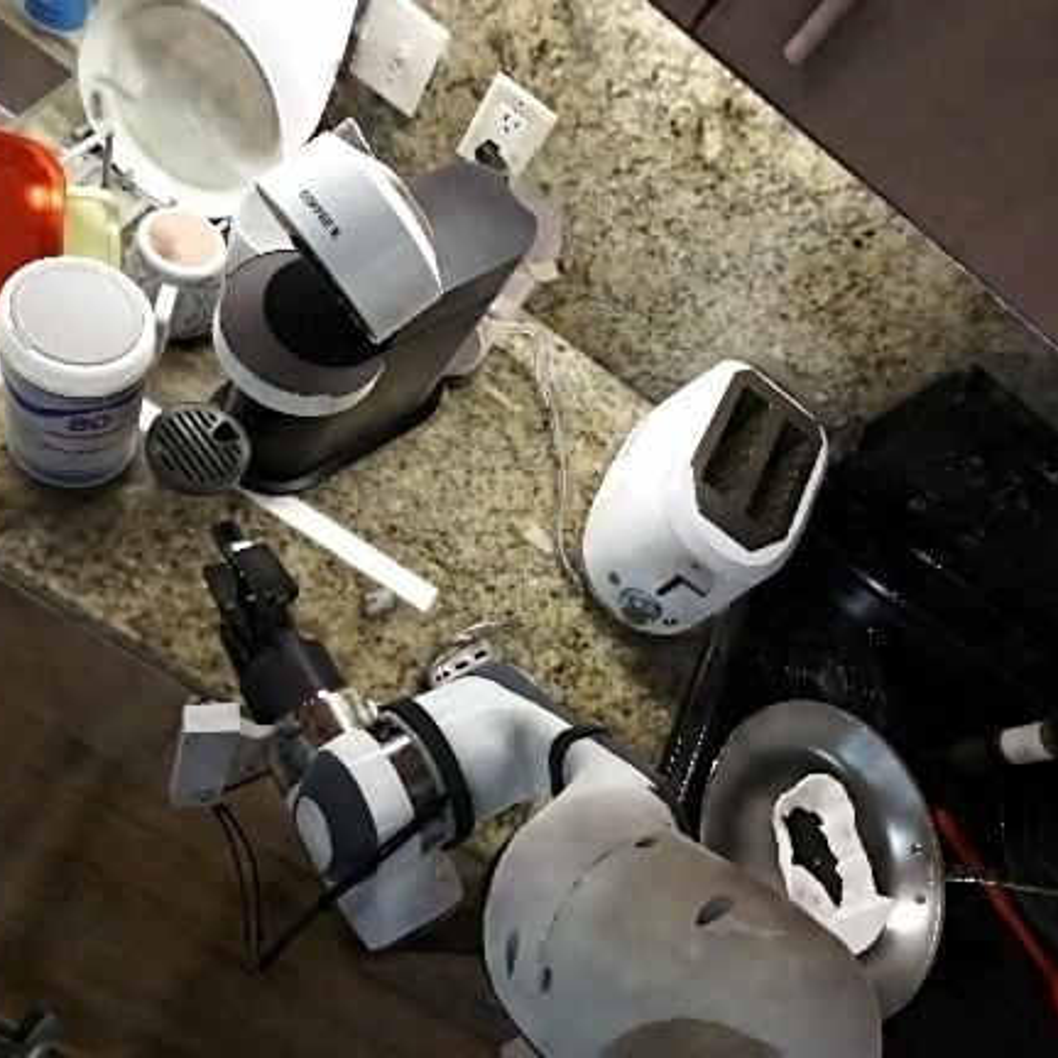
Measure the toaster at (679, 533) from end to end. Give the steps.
Real span ≈ 31.2 cm
Endpoints: (616, 619), (784, 394)
Span in pixels = √((784 − 616)² + (619 − 394)²) = 281 px
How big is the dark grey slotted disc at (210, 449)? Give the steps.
Real span ≈ 8.8 cm
Endpoints: (145, 449), (249, 449)
Span in pixels = 249 − 145 = 104 px
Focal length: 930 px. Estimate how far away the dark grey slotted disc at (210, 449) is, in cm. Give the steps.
Distance = focal length × real span ÷ span in pixels = 930 × 8.8 ÷ 104 = 78.7 cm
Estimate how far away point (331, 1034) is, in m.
1.568
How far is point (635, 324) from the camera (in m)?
1.120
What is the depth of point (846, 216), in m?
0.909
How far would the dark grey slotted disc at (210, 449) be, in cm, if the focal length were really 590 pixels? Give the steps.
Distance = focal length × real span ÷ span in pixels = 590 × 8.8 ÷ 104 = 49.9 cm
